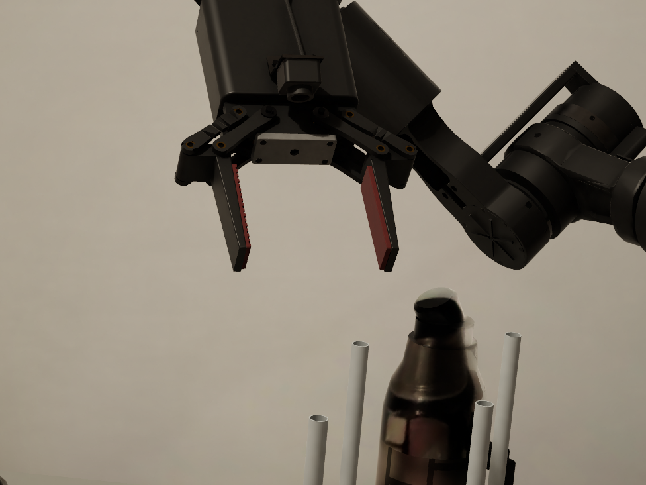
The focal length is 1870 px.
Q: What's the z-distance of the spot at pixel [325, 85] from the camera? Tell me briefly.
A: It's 1.22 metres away.
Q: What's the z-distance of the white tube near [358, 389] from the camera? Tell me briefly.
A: It's 1.20 metres away.
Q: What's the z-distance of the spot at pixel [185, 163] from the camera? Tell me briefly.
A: It's 1.17 metres away.
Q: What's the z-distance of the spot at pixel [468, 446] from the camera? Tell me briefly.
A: It's 1.76 metres away.
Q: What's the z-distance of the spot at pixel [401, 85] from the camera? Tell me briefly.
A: It's 1.36 metres away.
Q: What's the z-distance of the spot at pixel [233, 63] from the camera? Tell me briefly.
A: It's 1.22 metres away.
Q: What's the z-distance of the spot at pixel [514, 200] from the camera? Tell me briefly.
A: 1.37 metres from the camera.
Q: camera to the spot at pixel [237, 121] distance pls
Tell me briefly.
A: 1.19 metres.
